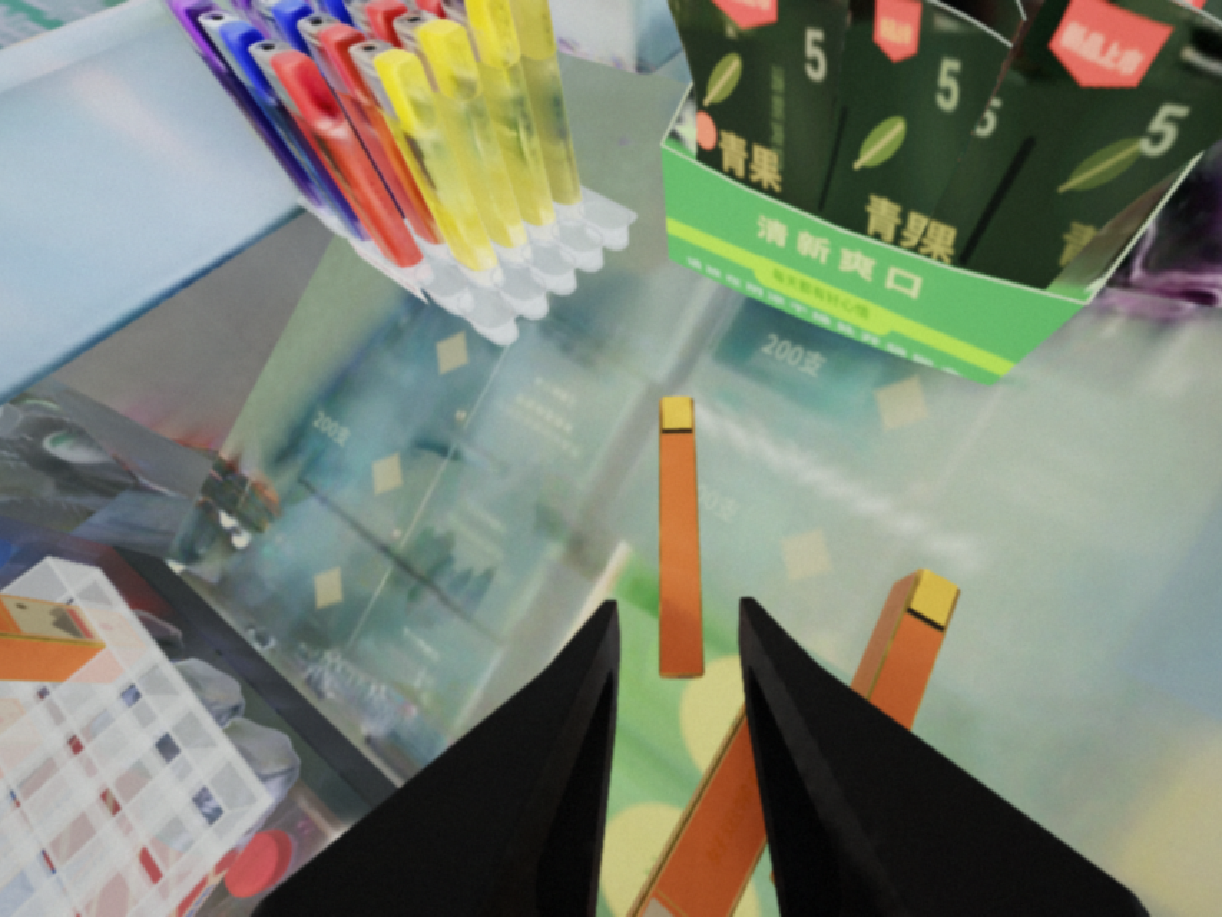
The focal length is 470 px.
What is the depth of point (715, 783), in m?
0.110
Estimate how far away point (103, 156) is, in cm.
16.5
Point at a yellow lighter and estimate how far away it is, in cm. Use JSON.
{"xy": [380, 60], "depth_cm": 13.1}
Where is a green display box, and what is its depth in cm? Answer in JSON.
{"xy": [964, 313], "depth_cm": 15.2}
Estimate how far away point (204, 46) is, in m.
0.156
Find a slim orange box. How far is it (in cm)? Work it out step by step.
Location: (684, 510)
Edges: (681, 397), (681, 678)
Size in pixels = 678 − 397 = 281 px
Physical size ≈ 8.1 cm
Depth = focal length × physical size / size in pixels = 470 × 8.1 / 281 = 13.5 cm
